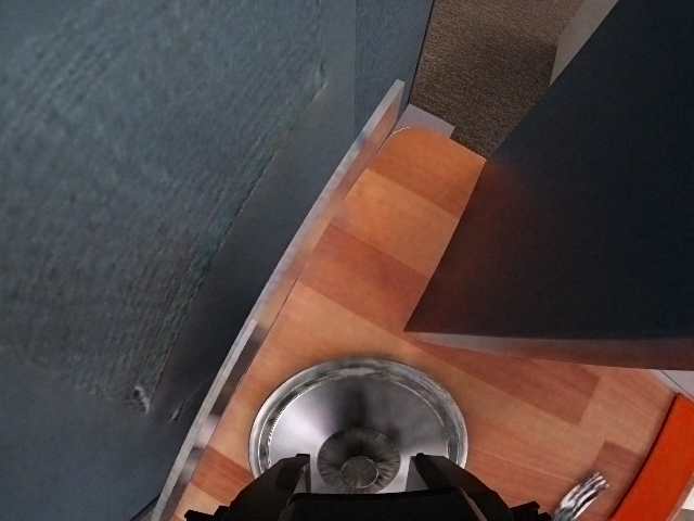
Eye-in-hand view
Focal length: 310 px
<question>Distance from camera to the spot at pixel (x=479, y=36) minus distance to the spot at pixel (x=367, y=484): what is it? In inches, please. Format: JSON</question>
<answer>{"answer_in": 25.9}</answer>
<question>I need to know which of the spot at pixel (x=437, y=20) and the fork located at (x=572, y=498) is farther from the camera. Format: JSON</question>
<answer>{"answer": "spot at pixel (x=437, y=20)"}</answer>
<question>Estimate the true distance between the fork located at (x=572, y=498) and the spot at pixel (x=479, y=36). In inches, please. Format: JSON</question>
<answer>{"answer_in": 44.0}</answer>
